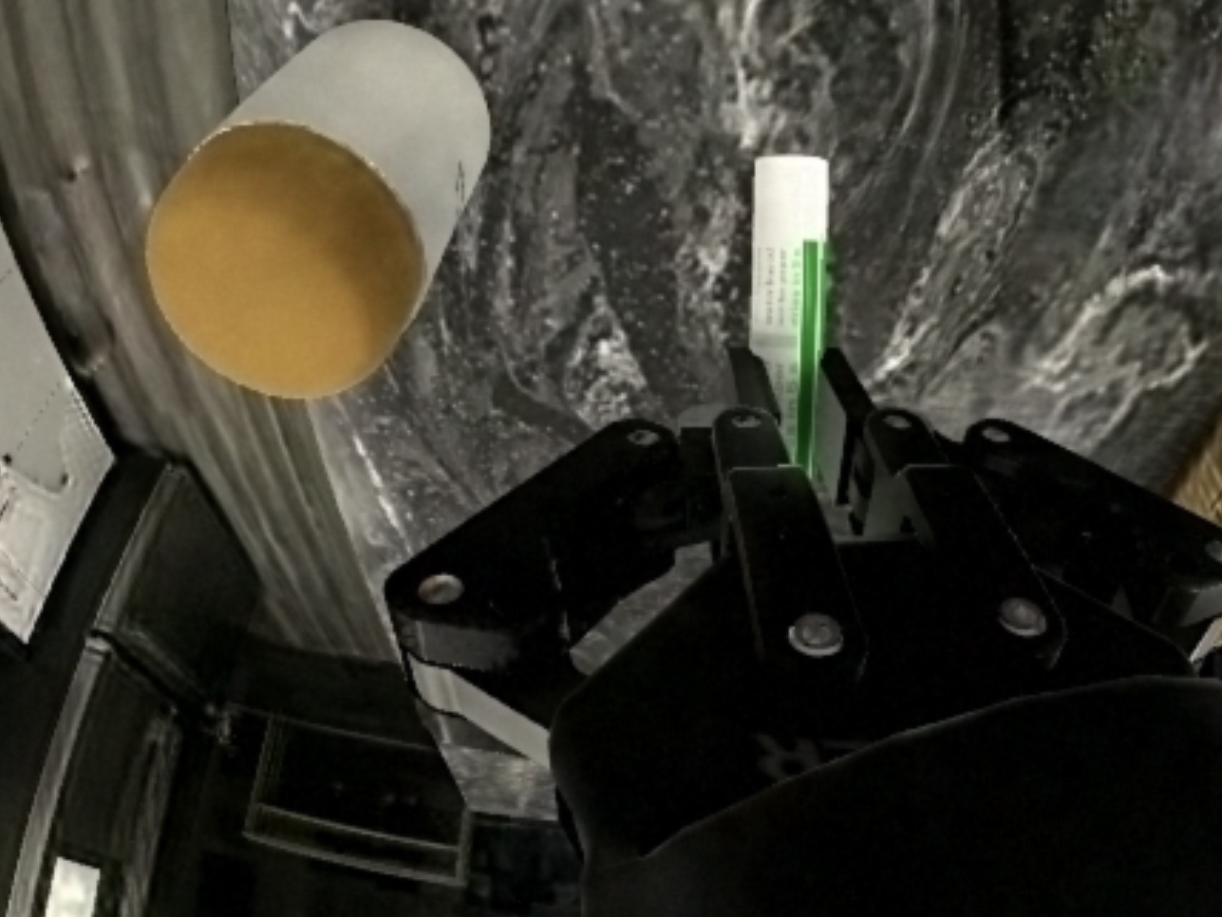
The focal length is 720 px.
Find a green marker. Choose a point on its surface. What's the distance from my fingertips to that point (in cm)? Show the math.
Where the fingertips would meet: at (780, 384), depth ≈ 17.4 cm
Green marker: at (801, 280), depth ≈ 15.6 cm
Forward = object depth - fingertip depth = 15.6 - 17.4 = -1.8 cm
Right of the fingertips ≈ 0.2 cm
Down from the fingertips ≈ -2.3 cm
Distance = sqrt(forward^2 + right^2 + down^2) = sqrt((-1.8)^2 + 0.2^2 + (-2.3)^2) = 2.9 cm
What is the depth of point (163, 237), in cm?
15.3
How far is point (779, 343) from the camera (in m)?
0.158
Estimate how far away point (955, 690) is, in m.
0.072
